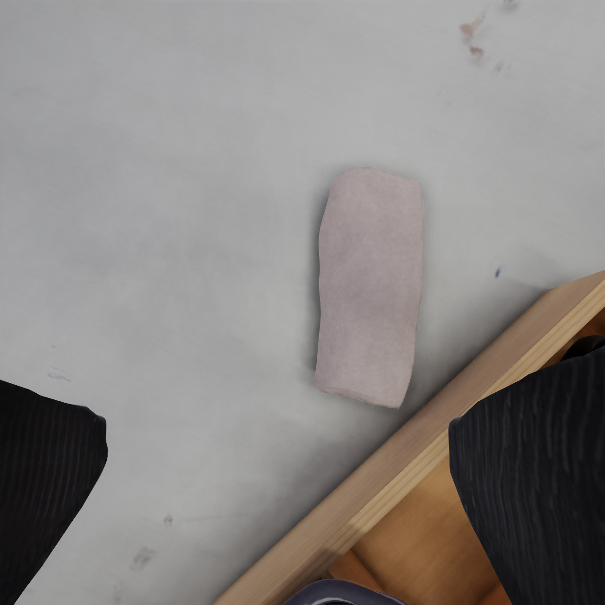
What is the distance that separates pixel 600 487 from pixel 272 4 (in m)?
0.265

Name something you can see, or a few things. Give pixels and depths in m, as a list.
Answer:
- pale rolled cloth (364, 205): 0.179 m

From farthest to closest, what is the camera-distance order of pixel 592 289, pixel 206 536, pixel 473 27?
pixel 473 27 > pixel 206 536 > pixel 592 289

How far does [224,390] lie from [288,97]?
157mm

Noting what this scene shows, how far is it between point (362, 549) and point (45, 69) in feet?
0.982

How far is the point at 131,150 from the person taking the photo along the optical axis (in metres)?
0.221

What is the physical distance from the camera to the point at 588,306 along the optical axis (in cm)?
15.1

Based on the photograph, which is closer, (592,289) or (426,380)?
(592,289)

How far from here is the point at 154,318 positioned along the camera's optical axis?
21.0cm

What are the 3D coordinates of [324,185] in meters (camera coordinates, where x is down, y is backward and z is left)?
(-0.061, -0.213, -0.011)

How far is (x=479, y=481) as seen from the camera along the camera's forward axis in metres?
0.068

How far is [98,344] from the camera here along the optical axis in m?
0.210

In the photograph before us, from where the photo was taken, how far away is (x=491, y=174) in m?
0.209

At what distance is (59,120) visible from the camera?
226mm

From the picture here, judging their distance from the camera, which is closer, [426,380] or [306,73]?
[426,380]

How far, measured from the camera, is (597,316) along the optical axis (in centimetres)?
17.4

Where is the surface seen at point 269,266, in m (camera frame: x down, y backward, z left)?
(-0.018, -0.210, 0.017)

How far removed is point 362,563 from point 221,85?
24.9 cm
